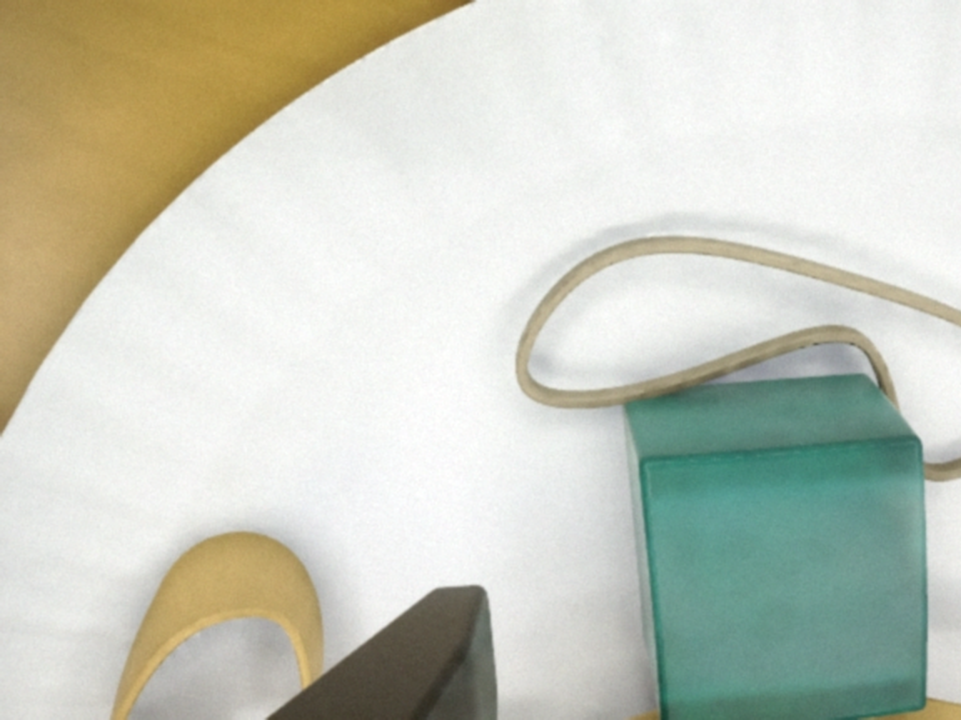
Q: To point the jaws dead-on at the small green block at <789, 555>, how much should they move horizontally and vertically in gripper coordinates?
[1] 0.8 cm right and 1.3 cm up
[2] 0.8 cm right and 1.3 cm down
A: 2
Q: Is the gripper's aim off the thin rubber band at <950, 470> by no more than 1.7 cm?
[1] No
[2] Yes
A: 1
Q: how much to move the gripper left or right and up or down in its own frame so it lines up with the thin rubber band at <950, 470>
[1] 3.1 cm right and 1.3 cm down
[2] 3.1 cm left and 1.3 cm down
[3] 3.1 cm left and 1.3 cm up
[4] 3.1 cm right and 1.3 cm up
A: 1
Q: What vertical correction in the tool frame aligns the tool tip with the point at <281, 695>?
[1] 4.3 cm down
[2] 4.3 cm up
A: 1
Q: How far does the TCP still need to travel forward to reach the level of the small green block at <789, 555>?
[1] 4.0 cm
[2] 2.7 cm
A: 1
